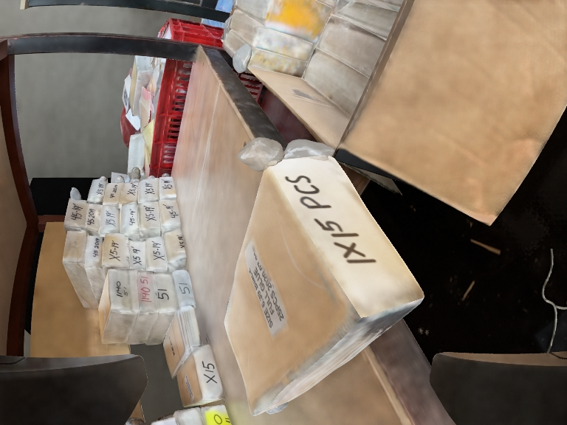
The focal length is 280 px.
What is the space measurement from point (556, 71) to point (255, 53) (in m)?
0.35

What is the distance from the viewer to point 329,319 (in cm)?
9.3

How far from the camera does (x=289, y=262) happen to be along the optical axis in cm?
11.8

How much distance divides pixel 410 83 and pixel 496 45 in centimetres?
7.6

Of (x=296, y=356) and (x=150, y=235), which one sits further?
(x=150, y=235)

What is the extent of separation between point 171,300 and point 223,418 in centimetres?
24.2

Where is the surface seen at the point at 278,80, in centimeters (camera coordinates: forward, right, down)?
(33.9, -0.6, -17.1)

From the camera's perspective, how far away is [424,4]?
13.5 centimetres

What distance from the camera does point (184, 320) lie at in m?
0.45

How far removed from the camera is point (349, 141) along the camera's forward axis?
0.20 m

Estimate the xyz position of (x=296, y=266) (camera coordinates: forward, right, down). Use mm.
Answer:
(112, 5, 22)

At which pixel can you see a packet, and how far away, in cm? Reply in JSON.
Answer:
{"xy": [114, 327], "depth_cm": 44.8}

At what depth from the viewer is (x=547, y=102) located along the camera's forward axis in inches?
5.49

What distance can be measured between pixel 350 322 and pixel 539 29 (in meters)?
0.24

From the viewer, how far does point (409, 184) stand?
20.4cm

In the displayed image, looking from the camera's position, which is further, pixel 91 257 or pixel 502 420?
pixel 91 257

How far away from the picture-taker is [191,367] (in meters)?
0.41

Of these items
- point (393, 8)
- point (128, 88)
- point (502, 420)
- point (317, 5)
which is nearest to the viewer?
point (502, 420)
